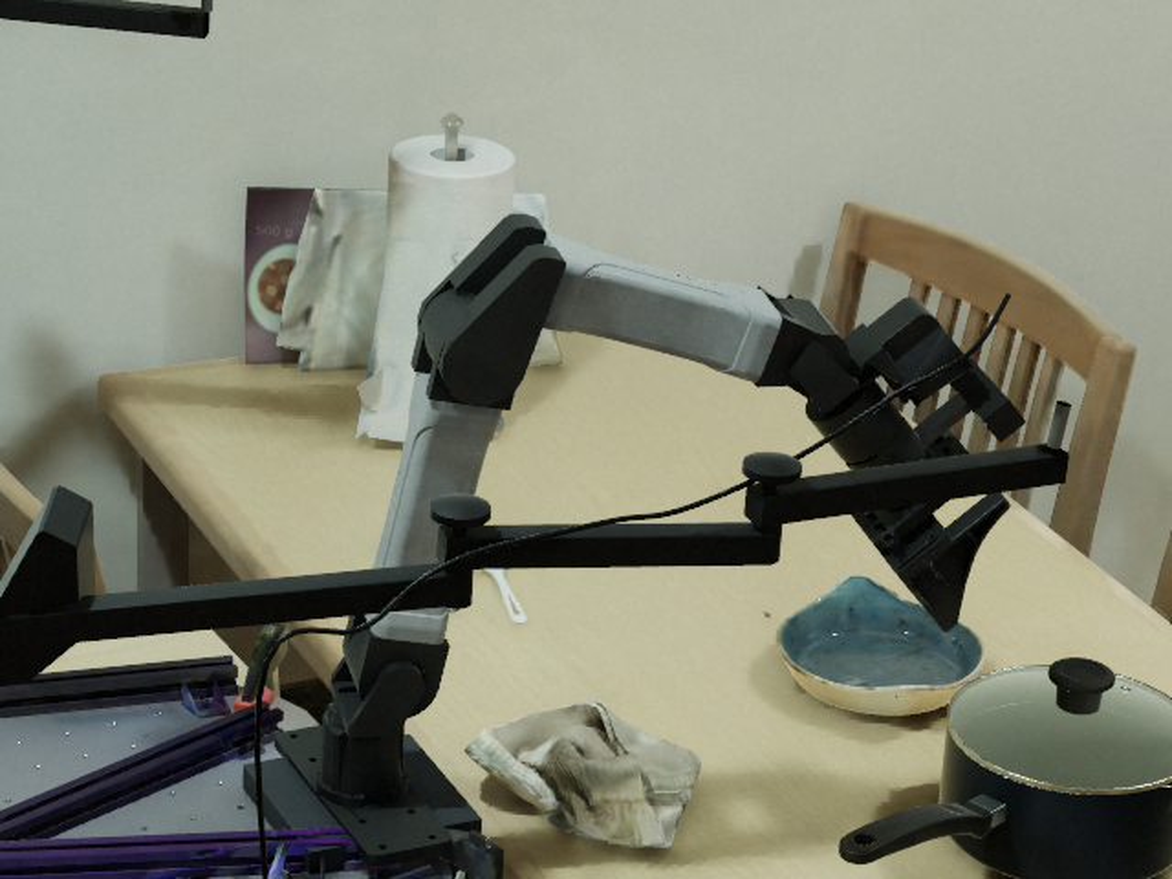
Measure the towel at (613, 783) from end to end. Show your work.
Actual span ≈ 16.8 cm
Opposite edges: (504, 723), (679, 820)
Span in pixels = √((679 − 504)² + (820 − 723)²) = 200 px
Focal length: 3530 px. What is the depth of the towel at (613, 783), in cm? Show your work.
Distance = focal length × actual span ÷ span in pixels = 3530 × 16.8 ÷ 200 = 296.5 cm
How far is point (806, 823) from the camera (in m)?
2.862
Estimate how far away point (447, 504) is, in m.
2.171
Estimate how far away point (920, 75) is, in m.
3.950
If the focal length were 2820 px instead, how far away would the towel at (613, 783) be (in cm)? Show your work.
Distance = focal length × actual span ÷ span in pixels = 2820 × 16.8 ÷ 200 = 236.9 cm
